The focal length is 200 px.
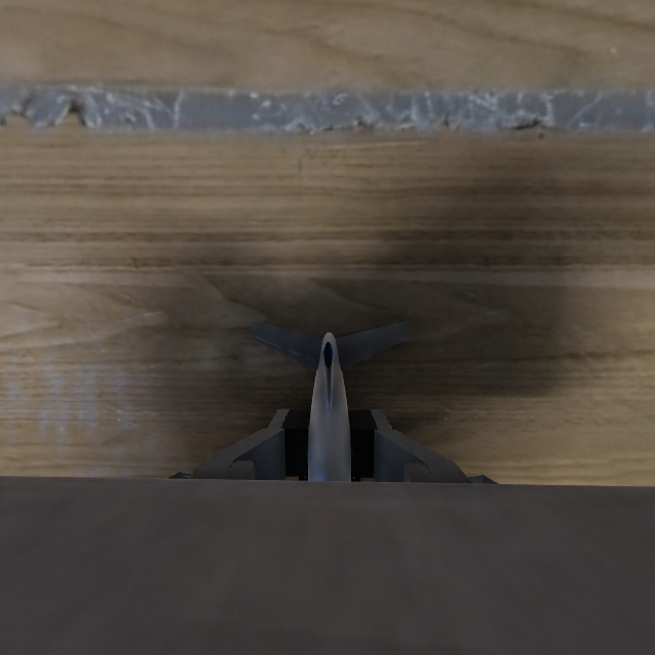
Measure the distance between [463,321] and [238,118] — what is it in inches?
6.07

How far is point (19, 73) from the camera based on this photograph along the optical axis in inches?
3.81

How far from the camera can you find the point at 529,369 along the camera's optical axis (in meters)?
0.11

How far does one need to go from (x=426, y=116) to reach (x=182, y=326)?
0.539 feet

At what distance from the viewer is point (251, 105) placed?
0.10m

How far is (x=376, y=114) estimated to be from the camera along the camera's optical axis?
0.323 ft

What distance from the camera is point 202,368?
11.0 cm

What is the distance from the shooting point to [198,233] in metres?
0.10

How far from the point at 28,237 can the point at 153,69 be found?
4.18 inches

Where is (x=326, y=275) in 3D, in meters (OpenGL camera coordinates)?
(0.000, 0.027, -0.105)

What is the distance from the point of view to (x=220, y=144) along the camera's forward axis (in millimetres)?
100

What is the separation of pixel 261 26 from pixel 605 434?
0.28m

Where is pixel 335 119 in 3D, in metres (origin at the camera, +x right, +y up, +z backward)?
(0.004, 0.103, -0.099)

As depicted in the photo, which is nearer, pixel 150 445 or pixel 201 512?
pixel 201 512

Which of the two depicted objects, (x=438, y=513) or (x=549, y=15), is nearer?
(x=438, y=513)

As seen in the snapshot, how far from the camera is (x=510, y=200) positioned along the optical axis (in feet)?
0.33

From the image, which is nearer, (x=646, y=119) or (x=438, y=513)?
(x=438, y=513)
